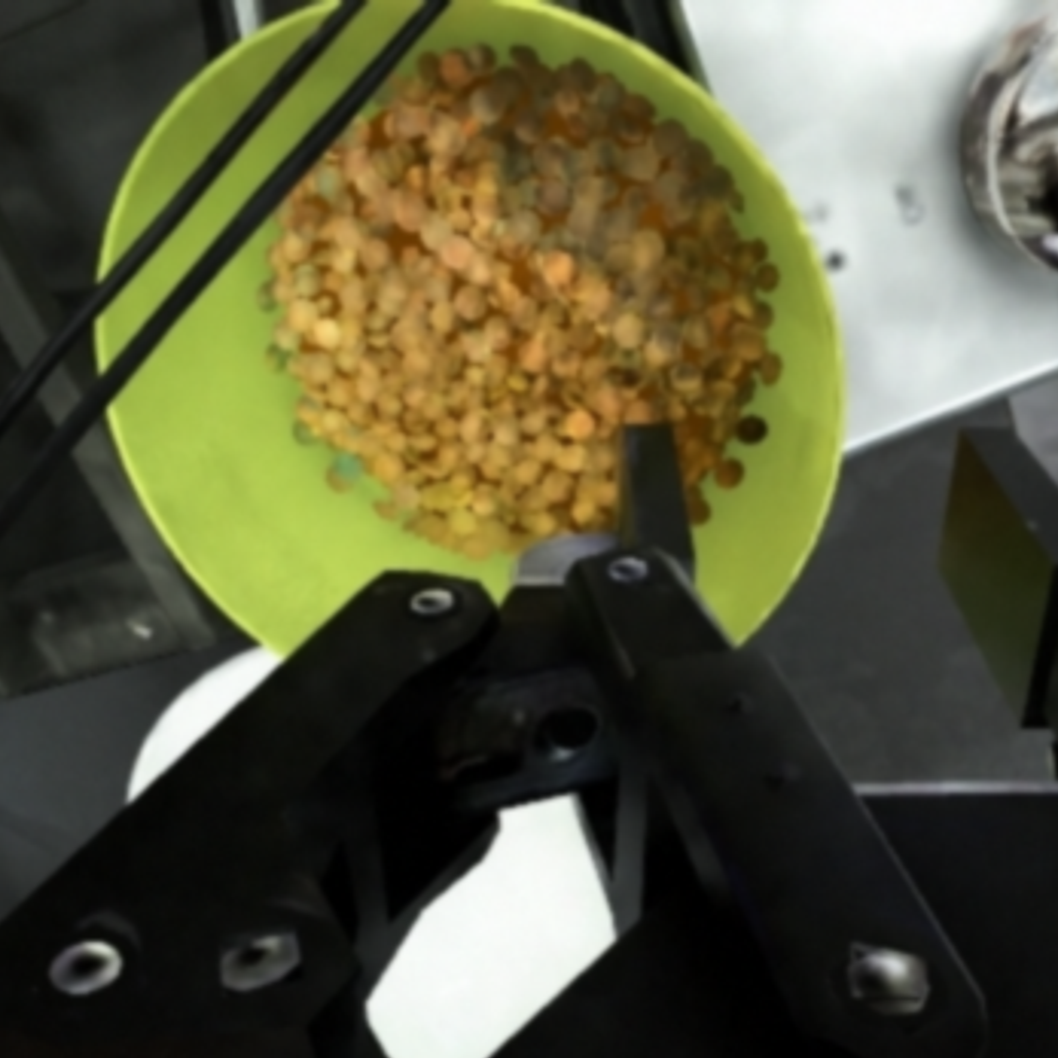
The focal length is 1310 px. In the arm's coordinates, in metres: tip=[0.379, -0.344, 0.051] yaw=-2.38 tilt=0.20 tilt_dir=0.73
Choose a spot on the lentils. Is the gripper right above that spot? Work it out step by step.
Lentils: pixel (535, 163)
Going straight down, the gripper lands at: (818, 377)
Gap right in the picture ~ -0.050 m
Gap up in the picture ~ 0.026 m
Picture right, in the arm's axes = (cos(yaw), sin(yaw)) = (cos(-2.38), sin(-2.38)) = (-0.724, -0.690)
Picture up, in the arm's axes = (-sin(yaw), cos(yaw)) = (0.690, -0.724)
Move = gap right * picture right + gap up * picture up = -0.050 * (-0.724, -0.690) + 0.026 * (0.690, -0.724) = (0.054, 0.016) m
Target = tip + move = (0.379, -0.344) + (0.054, 0.016) = (0.433, -0.328) m
Distance to move = sqrt(0.054**2 + 0.016**2) = 0.056 m
Lined up (within 0.02 m)? 0.056 >= 0.02, so no
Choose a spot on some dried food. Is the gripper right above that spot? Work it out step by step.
Dried food: pixel (529, 324)
Going straight down, the gripper lands at: (818, 377)
Gap right in the picture ~ -0.051 m
Gap up in the picture ~ -0.001 m
Picture right, in the arm's axes = (cos(yaw), sin(yaw)) = (cos(-2.38), sin(-2.38)) = (-0.724, -0.690)
Picture up, in the arm's axes = (-sin(yaw), cos(yaw)) = (0.690, -0.724)
Move = gap right * picture right + gap up * picture up = -0.051 * (-0.724, -0.690) + (-0.001) * (0.690, -0.724) = (0.036, 0.036) m
Target = tip + move = (0.379, -0.344) + (0.036, 0.036) = (0.415, -0.308) m
Distance to move = sqrt(0.036**2 + 0.036**2) = 0.051 m
Lined up (within 0.02 m)? 0.051 >= 0.02, so no
